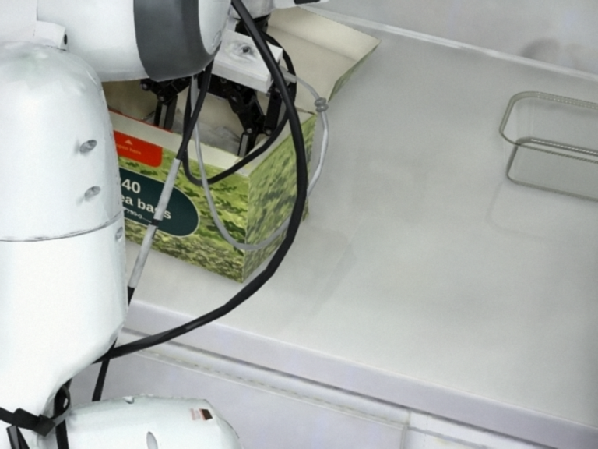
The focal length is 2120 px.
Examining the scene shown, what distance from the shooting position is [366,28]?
2370 mm

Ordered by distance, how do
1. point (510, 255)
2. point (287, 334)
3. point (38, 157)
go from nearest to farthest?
point (38, 157) → point (287, 334) → point (510, 255)

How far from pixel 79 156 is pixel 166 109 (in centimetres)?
67.5

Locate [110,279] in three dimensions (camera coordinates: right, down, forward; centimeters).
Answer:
(-11.9, 3.5, 133.7)

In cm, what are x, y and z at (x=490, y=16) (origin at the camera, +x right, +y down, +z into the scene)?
(21.0, -22.7, 232.1)

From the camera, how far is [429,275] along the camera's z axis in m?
2.001

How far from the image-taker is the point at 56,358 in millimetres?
1325

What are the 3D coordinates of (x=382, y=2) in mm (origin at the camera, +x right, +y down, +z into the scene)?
(93, -247, 2357)

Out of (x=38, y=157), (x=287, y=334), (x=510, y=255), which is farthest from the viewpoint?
(x=510, y=255)

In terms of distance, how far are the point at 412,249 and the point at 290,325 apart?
0.174m

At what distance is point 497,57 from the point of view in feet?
7.674

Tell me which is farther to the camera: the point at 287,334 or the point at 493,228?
the point at 493,228

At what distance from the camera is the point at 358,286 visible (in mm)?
1979

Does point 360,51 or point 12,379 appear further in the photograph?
point 360,51

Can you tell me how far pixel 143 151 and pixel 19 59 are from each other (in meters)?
0.640

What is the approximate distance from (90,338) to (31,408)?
5.7 cm

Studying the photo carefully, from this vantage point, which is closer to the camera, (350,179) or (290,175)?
(290,175)

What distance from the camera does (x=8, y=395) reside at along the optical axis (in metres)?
1.328

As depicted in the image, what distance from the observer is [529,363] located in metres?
1.904

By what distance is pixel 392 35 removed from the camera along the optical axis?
7.749 feet

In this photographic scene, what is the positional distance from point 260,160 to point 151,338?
1.468 feet

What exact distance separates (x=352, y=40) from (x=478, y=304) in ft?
1.013

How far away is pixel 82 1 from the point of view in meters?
1.332
